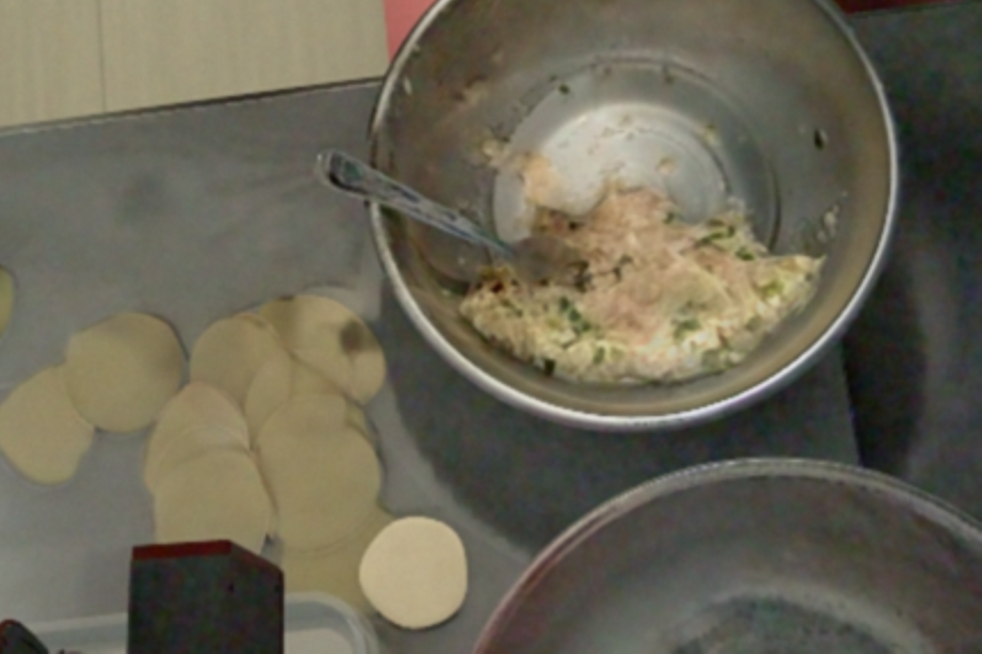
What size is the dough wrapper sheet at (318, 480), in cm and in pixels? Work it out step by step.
True size ≈ 7.7 cm
Edge pixels: (304, 398), (330, 546)
Size in pixels = √((330 − 304)² + (546 − 398)²) = 150 px
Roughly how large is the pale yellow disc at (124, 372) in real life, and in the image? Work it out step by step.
True size ≈ 6.4 cm
Edge pixels: (64, 383), (183, 363)
Size in pixels = √((183 − 64)² + (383 − 363)²) = 121 px
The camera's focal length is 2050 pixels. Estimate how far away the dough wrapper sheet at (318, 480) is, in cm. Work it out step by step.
Depth = focal length × true size / size in pixels = 2050 × 7.7 / 150 = 105.2 cm
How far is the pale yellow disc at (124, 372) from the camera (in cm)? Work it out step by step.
Depth = focal length × true size / size in pixels = 2050 × 6.4 / 121 = 108.4 cm
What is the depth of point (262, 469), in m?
1.066
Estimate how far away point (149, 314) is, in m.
1.103
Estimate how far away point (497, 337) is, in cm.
104.7
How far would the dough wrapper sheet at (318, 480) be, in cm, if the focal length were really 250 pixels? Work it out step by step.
Depth = focal length × true size / size in pixels = 250 × 7.7 / 150 = 12.8 cm
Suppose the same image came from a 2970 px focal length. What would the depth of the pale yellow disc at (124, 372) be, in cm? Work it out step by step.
Depth = focal length × true size / size in pixels = 2970 × 6.4 / 121 = 157.1 cm
